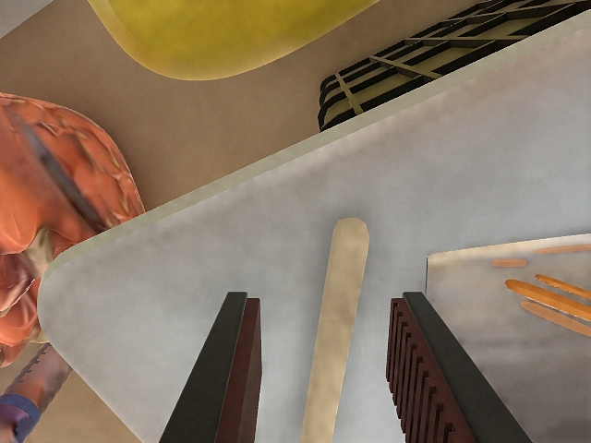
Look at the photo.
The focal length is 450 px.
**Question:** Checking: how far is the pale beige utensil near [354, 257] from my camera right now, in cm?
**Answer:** Roughly 10.5 centimeters.

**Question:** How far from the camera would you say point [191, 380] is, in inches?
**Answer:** About 2.9 inches from the camera.

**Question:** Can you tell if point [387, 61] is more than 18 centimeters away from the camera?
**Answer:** yes

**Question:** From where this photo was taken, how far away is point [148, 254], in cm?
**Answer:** Around 11.9 centimeters.

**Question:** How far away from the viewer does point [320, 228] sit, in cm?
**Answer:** Point [320, 228] sits about 11.6 centimeters away.

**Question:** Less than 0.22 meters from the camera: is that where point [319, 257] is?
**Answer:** yes

